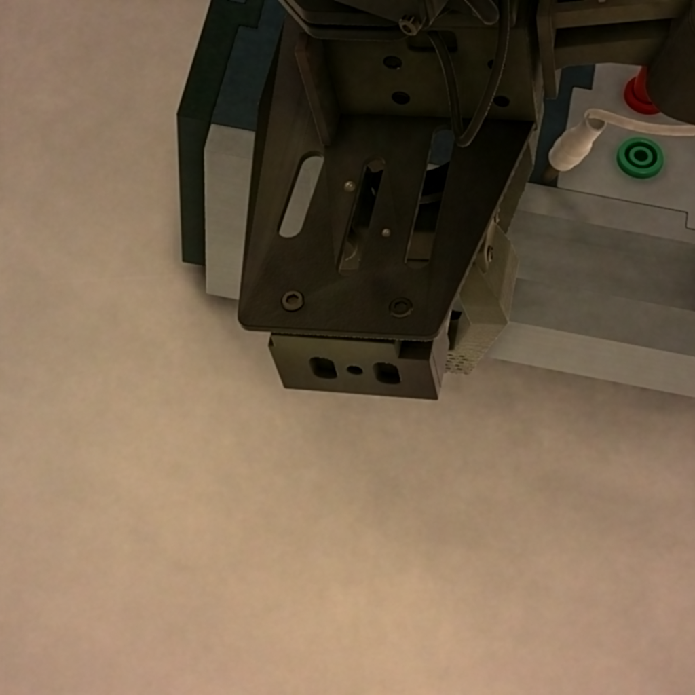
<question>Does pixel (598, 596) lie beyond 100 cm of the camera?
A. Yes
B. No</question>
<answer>B.</answer>
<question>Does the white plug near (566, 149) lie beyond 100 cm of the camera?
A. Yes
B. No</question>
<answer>B.</answer>
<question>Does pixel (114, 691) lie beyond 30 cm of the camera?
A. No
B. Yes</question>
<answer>B.</answer>
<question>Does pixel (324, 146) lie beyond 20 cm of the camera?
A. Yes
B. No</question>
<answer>A.</answer>
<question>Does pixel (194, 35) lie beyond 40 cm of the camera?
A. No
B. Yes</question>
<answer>B.</answer>
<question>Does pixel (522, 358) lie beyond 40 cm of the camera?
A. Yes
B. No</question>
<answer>A.</answer>
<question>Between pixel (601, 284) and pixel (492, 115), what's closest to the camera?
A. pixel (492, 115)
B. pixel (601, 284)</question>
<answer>A.</answer>
